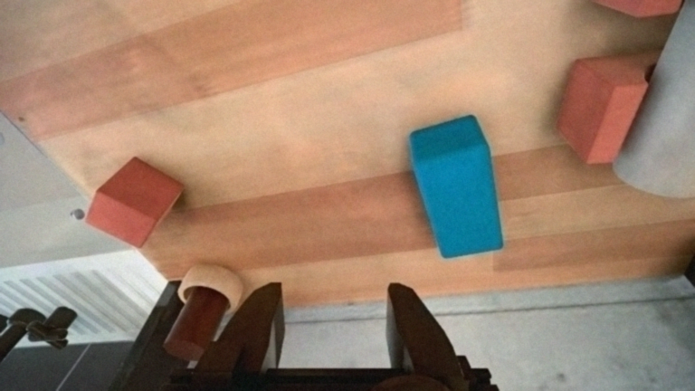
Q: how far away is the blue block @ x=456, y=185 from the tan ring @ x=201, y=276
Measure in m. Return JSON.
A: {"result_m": 0.176}
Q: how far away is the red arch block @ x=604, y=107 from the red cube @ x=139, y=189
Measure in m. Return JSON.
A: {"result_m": 0.199}
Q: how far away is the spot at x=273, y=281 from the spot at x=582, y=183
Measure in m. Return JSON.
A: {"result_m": 0.196}
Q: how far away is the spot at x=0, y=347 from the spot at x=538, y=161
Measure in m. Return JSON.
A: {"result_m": 0.424}
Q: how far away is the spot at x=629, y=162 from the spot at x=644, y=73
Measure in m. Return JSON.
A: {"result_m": 0.031}
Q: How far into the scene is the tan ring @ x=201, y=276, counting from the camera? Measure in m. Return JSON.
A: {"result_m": 0.219}
